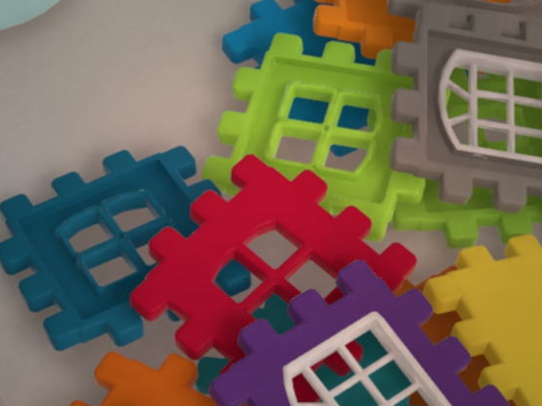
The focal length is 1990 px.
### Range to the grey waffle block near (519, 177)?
Maybe 19.6 inches.

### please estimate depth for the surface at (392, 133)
20.0 inches.

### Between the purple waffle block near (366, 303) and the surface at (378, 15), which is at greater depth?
The surface at (378, 15) is further away.

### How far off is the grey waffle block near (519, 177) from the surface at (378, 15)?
Roughly 2.7 inches.

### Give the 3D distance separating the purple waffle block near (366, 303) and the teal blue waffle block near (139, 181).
Looks like 3.0 inches.

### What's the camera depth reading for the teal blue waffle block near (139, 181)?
It's roughly 19.7 inches from the lens.

